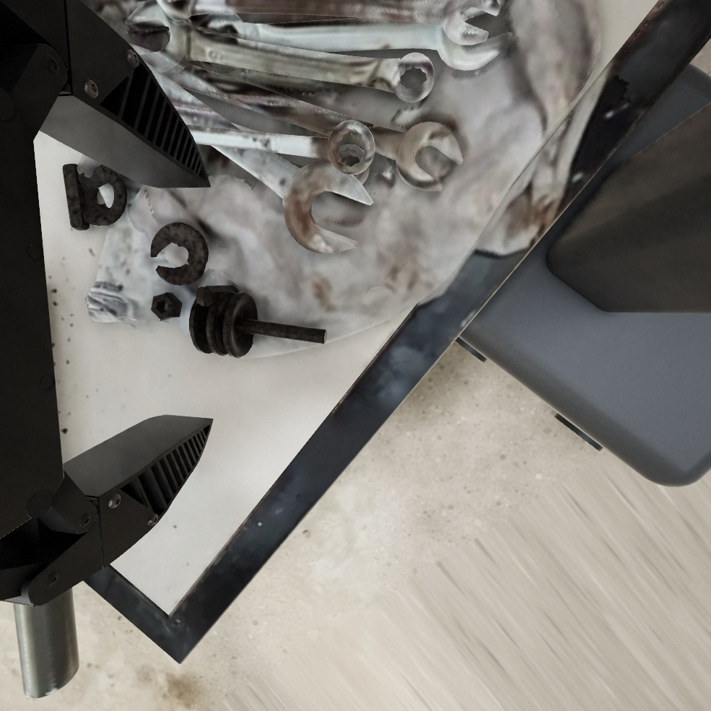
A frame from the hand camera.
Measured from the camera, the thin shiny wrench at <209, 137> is 0.170 m away.
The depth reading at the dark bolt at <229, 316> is 0.164 m.
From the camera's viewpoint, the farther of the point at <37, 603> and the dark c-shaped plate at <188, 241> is the dark c-shaped plate at <188, 241>.
